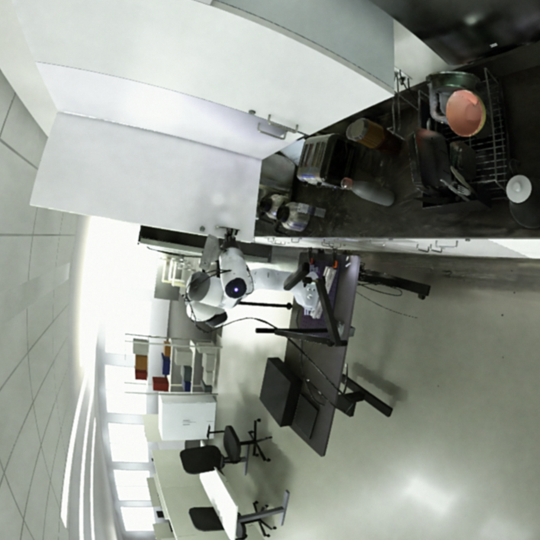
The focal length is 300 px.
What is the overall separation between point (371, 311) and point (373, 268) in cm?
36.0

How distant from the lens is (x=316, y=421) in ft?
5.366

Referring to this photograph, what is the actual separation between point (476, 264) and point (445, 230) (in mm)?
907

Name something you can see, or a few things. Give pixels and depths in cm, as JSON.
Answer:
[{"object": "cupboard", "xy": [137, 27], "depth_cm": 45.5}]

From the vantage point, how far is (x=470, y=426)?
4.674 ft

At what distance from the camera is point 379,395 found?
2155 mm

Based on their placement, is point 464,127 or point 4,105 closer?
point 464,127

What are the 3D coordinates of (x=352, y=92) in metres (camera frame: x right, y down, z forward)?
(0.202, -0.439, 0.640)

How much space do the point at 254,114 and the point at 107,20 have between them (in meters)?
0.541

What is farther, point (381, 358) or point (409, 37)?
point (381, 358)

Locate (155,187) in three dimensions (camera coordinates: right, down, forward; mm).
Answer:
(-457, -316, 1110)

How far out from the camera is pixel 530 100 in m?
0.593

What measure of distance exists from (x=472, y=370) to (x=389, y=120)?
152.8cm

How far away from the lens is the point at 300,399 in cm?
179.2

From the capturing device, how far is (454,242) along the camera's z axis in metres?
1.086

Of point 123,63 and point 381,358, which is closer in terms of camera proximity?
point 123,63

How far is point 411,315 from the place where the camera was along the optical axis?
1990 millimetres

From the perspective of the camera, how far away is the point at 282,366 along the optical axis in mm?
1977
